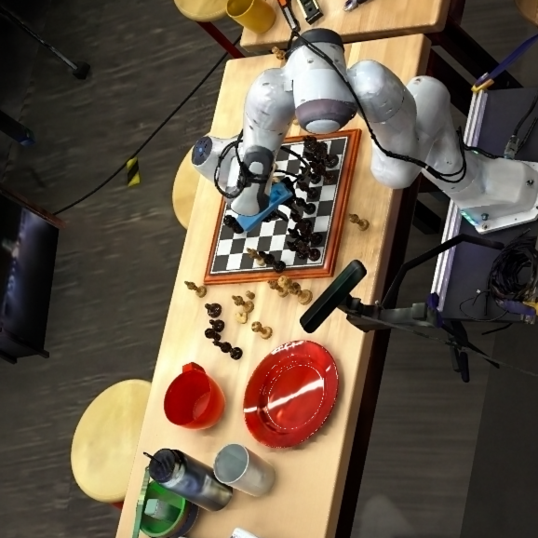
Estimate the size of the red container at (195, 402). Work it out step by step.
Real size ≈ 14.5 cm
Opposite edges: (170, 383), (220, 418)
Apparent size = √((220 − 170)² + (418 − 383)²) = 61 px
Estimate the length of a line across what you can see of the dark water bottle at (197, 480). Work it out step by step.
Real size ≈ 8.9 cm
Opposite edges: (188, 500), (206, 464)
Apparent size = √((206 − 188)² + (500 − 464)²) = 40 px
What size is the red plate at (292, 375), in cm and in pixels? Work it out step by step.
Real size ≈ 25.7 cm
Opposite edges: (265, 445), (316, 343)
Apparent size = √((316 − 265)² + (445 − 343)²) = 114 px
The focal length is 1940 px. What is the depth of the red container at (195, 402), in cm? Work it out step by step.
Distance from the camera = focal length × real size / apparent size = 1940 × 14.5 / 61 = 461.1 cm
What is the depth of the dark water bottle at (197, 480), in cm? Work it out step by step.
Distance from the camera = focal length × real size / apparent size = 1940 × 8.9 / 40 = 431.6 cm
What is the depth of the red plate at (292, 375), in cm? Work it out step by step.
Distance from the camera = focal length × real size / apparent size = 1940 × 25.7 / 114 = 437.4 cm
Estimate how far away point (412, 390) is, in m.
5.463
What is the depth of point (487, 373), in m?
5.340
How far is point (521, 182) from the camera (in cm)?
427.4
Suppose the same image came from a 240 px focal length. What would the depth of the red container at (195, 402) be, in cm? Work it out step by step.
Distance from the camera = focal length × real size / apparent size = 240 × 14.5 / 61 = 57.0 cm
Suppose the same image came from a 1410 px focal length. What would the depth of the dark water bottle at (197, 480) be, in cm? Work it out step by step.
Distance from the camera = focal length × real size / apparent size = 1410 × 8.9 / 40 = 313.7 cm
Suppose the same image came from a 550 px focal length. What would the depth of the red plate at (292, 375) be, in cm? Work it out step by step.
Distance from the camera = focal length × real size / apparent size = 550 × 25.7 / 114 = 124.0 cm
